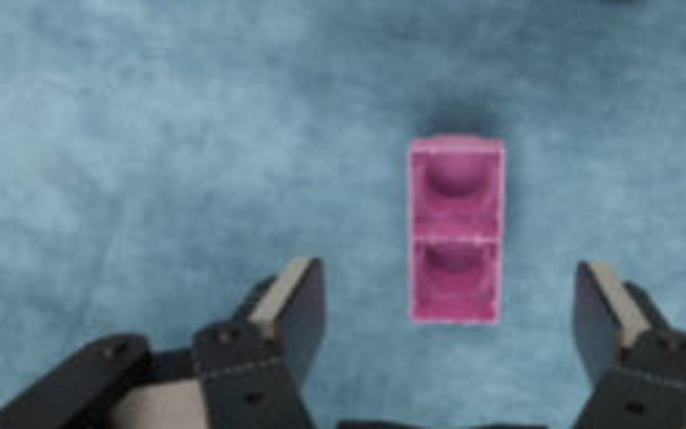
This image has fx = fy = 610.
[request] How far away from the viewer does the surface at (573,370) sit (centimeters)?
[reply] 24.6
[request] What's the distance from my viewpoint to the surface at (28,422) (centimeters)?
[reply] 9.4
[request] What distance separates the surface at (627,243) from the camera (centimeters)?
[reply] 22.7
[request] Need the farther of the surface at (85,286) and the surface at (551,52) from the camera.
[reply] surface at (85,286)
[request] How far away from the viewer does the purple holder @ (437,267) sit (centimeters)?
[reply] 24.2
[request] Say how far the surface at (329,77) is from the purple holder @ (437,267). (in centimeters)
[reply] 8.5
